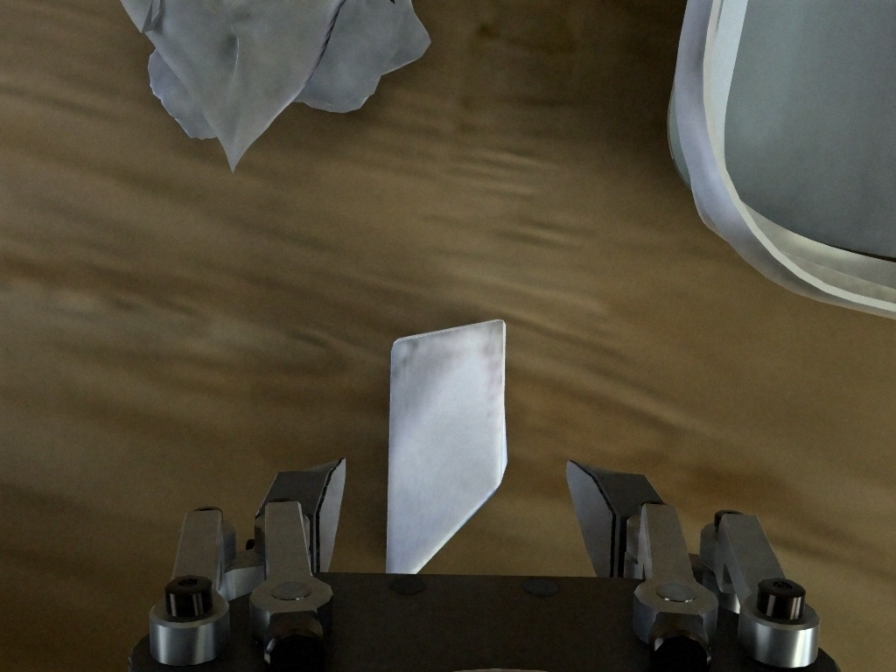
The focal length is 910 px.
| end effector aim correction toward the point at (694, 282) | 91 mm to the right, 36 mm up |
| Vertical direction from the tool axis to the point at (116, 197) in wrist view | Up |
| the point at (116, 197) L/R of the fingertips | Left |
| end-effector offset to the point at (488, 520) | 15 mm to the right, 50 mm down, 93 mm forward |
